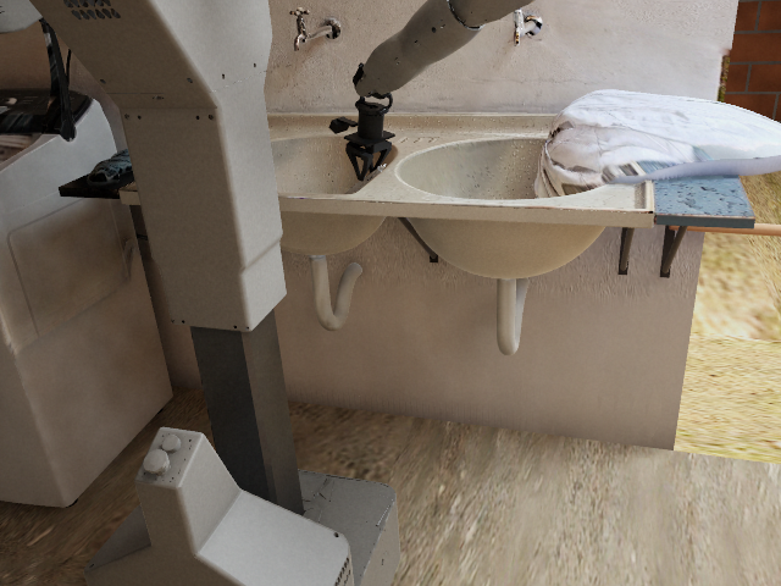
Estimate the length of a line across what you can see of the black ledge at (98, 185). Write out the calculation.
True size ≈ 15.9 cm
Edge pixels: (58, 188), (127, 184)
Apparent size = √((127 − 58)² + (188 − 184)²) = 69 px
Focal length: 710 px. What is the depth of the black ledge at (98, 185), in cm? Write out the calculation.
Depth = focal length × true size / apparent size = 710 × 15.9 / 69 = 163.6 cm
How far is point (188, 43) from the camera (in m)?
0.975
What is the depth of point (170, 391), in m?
2.429
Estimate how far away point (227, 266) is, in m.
1.189
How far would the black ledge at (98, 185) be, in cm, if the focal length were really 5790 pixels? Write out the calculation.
Depth = focal length × true size / apparent size = 5790 × 15.9 / 69 = 1334.2 cm
